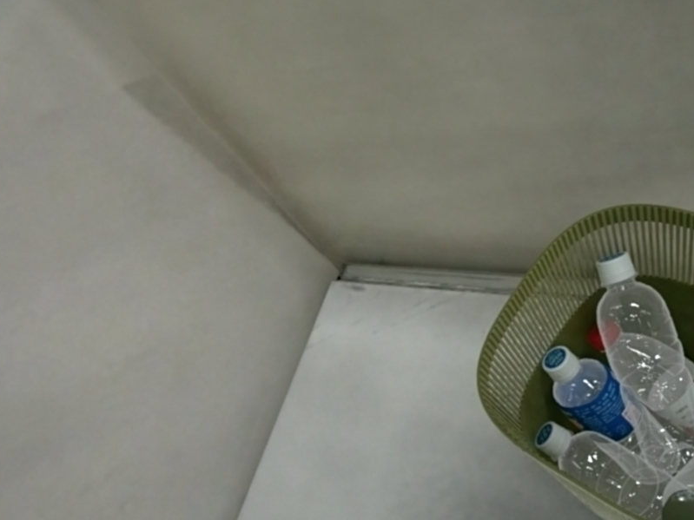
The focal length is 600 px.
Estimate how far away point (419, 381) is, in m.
0.86
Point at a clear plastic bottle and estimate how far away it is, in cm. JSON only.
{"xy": [639, 312], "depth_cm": 52.6}
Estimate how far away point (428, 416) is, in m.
0.83
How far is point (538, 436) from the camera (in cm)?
59.8
